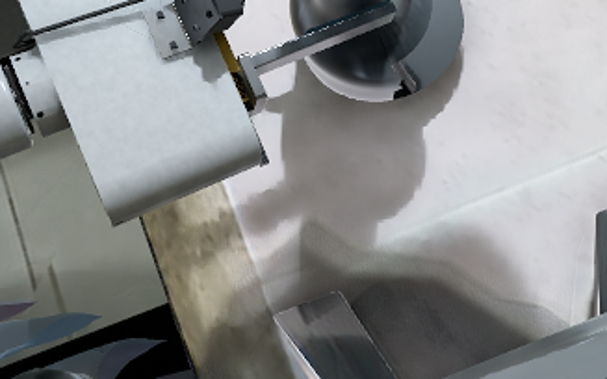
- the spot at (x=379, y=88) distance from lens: 71 centimeters
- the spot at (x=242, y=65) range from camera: 60 centimeters
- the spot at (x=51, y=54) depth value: 59 centimeters
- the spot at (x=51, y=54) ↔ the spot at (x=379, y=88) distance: 22 centimeters
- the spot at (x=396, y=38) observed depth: 68 centimeters
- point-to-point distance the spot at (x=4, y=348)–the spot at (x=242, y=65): 64 centimeters
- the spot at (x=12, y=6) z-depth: 144 centimeters
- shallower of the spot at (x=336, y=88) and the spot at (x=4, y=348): the spot at (x=336, y=88)
